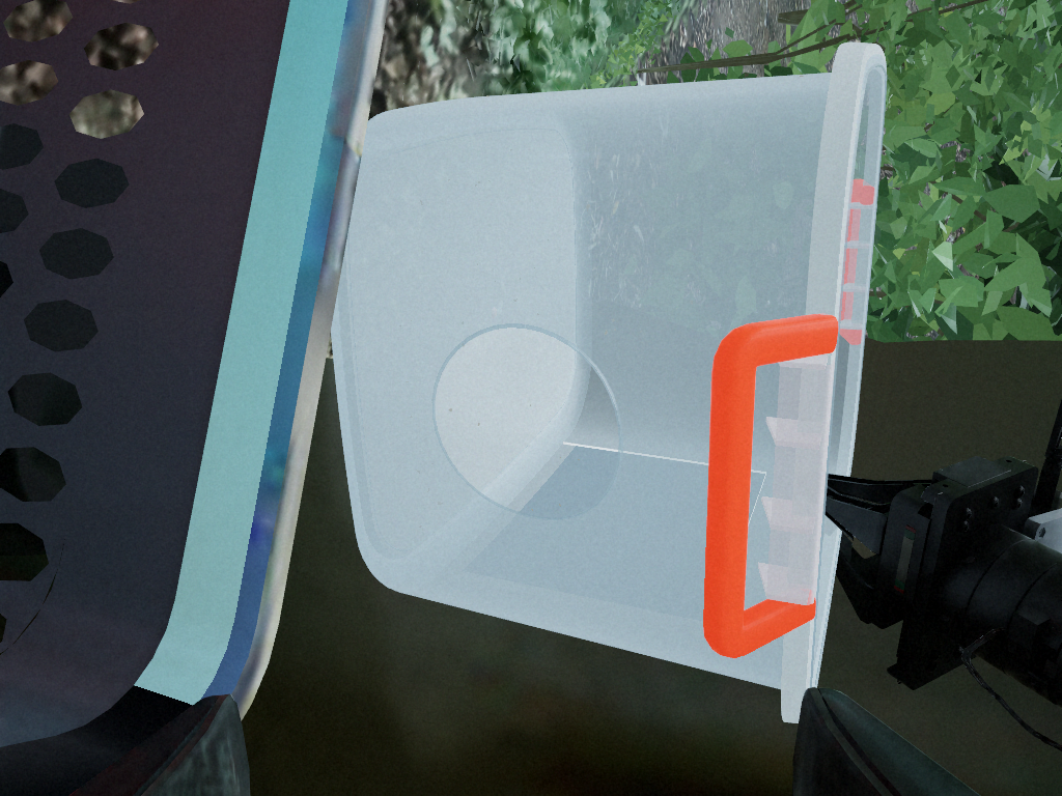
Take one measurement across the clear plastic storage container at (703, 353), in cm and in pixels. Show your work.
Actual size ≈ 18.5 cm
Edge pixels: (570, 636), (620, 87)
Size in pixels = √((620 − 570)² + (636 − 87)²) = 551 px
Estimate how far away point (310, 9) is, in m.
0.248
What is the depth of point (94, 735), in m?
0.203
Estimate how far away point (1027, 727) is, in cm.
34.9
